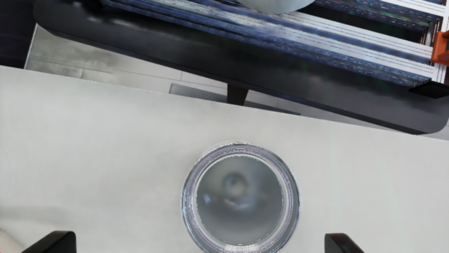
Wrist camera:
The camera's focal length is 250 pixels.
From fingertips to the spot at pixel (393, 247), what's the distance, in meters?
Approximately 0.267 m.
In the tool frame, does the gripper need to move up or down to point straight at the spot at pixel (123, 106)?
In the gripper frame, pointing straight at the spot at pixel (123, 106) requires the gripper to move up.
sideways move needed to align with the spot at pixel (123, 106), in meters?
About 0.107 m to the left.
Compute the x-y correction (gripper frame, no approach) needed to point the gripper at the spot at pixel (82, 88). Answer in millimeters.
The sideways and vertical offset from the gripper's axis to the spot at pixel (82, 88) is 155 mm to the left and 76 mm up.
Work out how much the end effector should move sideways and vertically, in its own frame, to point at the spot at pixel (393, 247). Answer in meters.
Shift 0.189 m to the right and 0.096 m down.
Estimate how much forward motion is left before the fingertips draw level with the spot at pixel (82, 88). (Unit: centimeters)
Looks like 19.2 cm.
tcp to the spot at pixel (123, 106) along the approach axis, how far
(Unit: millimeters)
Roughly 188 mm ahead of the tips.
